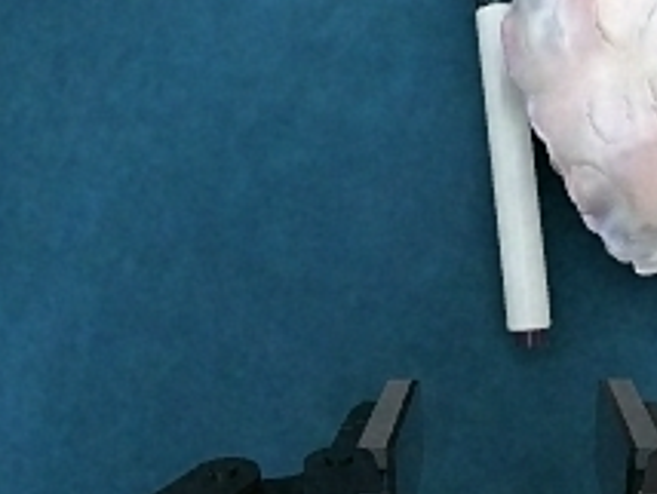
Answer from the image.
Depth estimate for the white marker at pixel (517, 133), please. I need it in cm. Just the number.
22.3
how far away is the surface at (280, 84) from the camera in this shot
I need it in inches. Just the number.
10.2
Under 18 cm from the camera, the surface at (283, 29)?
no
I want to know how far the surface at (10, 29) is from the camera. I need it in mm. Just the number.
295
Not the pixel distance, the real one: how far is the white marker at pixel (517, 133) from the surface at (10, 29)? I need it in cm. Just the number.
22.3
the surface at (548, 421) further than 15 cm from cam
yes
